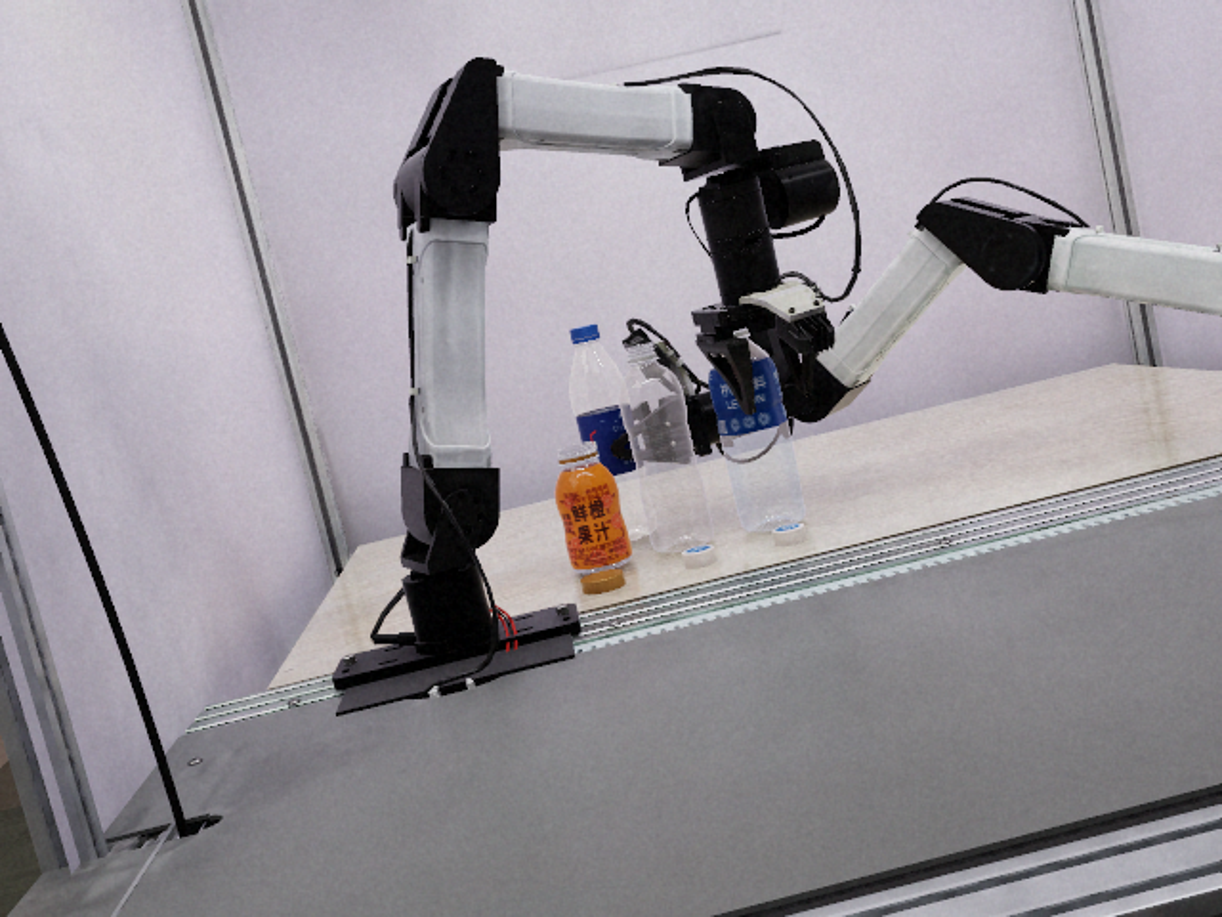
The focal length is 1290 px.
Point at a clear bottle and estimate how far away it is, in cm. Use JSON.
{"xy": [676, 476], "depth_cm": 122.7}
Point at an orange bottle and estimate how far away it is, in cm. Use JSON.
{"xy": [581, 484], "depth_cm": 121.8}
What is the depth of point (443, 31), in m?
1.75
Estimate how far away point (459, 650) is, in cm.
100.8
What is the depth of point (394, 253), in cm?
177.6
